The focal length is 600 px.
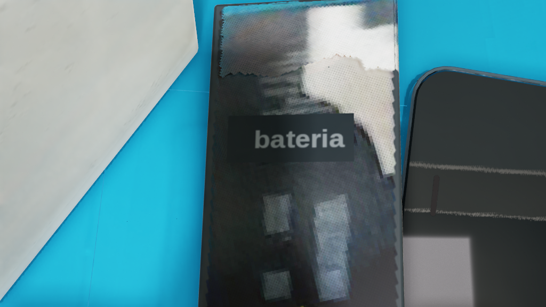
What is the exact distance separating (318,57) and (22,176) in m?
0.08

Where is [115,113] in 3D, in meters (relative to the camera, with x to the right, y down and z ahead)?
(-0.034, -0.009, 0.130)

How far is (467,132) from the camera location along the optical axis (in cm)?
14.7

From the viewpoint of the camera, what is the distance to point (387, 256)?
13.6 cm

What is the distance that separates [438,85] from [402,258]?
0.146 feet

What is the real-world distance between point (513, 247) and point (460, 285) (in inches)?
0.62

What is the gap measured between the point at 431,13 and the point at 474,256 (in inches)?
2.62

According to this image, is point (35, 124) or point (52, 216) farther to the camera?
point (52, 216)

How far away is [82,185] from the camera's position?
0.14 meters

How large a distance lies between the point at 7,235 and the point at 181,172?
0.150ft

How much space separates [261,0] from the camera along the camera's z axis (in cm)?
16.2

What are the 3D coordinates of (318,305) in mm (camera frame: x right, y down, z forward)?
(10, 35, 136)

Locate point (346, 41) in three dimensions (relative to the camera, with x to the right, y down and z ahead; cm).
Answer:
(1.8, -2.8, 14.9)

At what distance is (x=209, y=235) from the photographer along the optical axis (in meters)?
0.14

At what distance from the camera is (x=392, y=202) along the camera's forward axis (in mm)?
139

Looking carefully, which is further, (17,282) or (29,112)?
(17,282)

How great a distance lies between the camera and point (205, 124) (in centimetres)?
15.5

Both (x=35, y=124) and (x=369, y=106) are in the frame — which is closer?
(x=35, y=124)

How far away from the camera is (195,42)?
0.493 feet

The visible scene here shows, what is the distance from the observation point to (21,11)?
0.08 m

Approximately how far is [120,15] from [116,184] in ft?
0.19
